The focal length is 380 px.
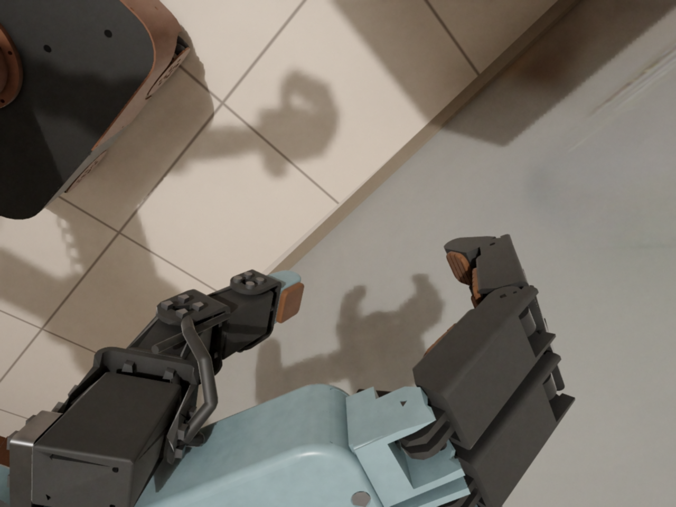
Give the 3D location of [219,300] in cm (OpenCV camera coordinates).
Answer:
(-5.0, 2.0, 16.2)

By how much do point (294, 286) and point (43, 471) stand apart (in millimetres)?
120

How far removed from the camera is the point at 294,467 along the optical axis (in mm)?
97

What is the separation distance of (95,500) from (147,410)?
2.2 cm

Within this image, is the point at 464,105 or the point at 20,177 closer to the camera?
the point at 20,177

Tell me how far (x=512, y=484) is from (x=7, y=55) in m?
0.904

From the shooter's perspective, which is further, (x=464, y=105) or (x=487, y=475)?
(x=464, y=105)

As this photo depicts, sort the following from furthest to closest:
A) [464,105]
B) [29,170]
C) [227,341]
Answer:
[464,105] > [29,170] > [227,341]

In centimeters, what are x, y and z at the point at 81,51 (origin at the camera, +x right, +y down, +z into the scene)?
(-44.6, -35.1, 66.2)

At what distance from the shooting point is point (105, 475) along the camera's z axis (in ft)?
0.292

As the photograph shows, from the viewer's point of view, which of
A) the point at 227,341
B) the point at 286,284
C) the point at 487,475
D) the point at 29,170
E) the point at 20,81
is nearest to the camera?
the point at 487,475

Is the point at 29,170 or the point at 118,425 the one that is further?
the point at 29,170

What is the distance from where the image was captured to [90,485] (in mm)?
90

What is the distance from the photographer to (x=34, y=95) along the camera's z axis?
691 millimetres

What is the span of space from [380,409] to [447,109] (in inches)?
41.56

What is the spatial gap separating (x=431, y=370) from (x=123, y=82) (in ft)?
2.611

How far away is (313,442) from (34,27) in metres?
0.851

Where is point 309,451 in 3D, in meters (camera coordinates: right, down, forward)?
(-0.007, 0.050, 0.097)

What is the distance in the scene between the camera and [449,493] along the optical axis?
10.3 centimetres

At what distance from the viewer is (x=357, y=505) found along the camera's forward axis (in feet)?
0.331

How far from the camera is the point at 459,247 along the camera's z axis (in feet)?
0.606

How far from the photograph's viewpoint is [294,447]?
3.88 inches

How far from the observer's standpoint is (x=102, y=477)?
0.089 metres
